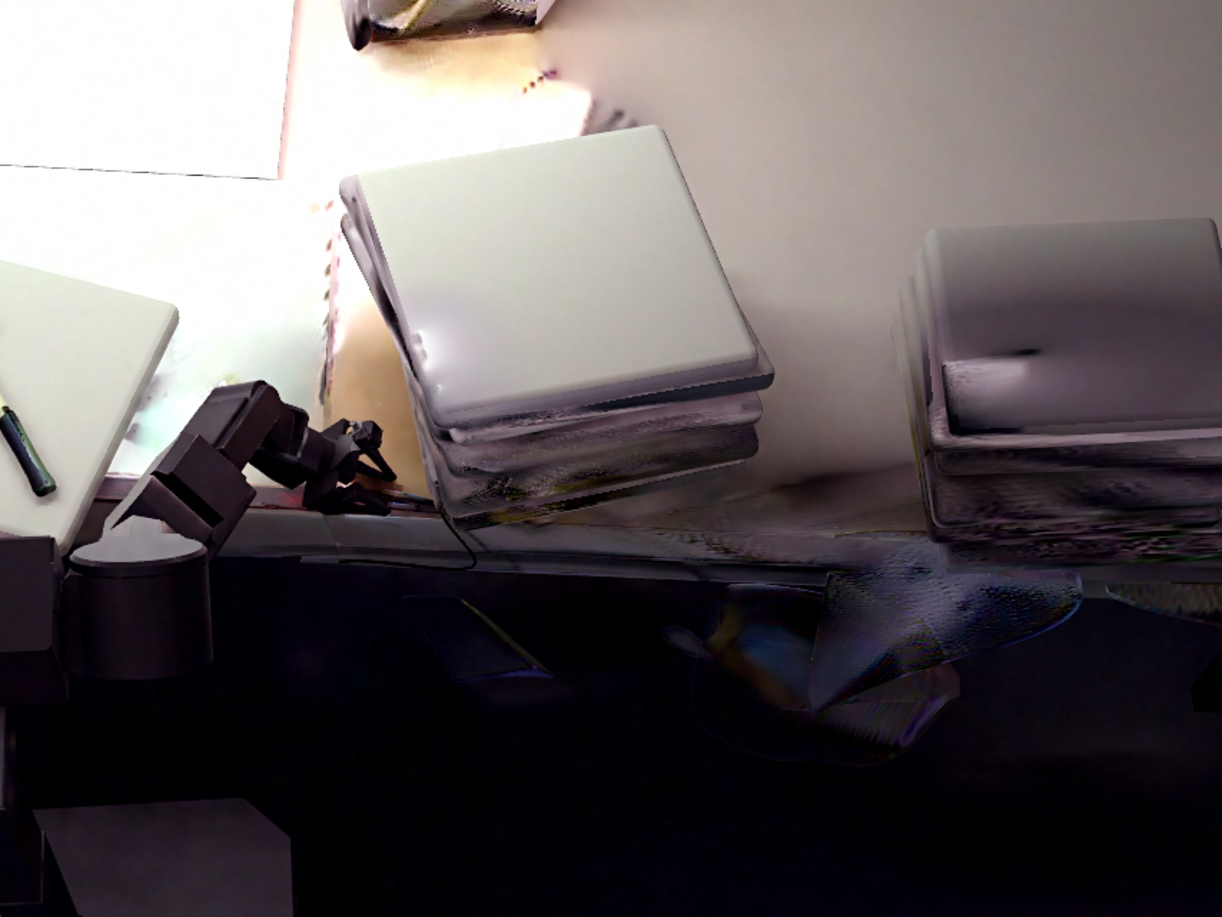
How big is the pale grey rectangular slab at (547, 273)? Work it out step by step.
Real size ≈ 36.7 cm
Edge pixels: (392, 303), (712, 243)
Size in the image = √((712 - 392)² + (303 - 243)²) = 326 px
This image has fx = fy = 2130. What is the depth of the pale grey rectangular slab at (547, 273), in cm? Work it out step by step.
Depth = focal length · real size / size in the image = 2130 · 36.7 / 326 = 239.8 cm
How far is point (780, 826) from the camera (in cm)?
311.4
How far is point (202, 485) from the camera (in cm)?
227.0
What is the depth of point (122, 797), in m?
3.084
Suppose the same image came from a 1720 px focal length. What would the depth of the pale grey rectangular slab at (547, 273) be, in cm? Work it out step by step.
Depth = focal length · real size / size in the image = 1720 · 36.7 / 326 = 193.6 cm
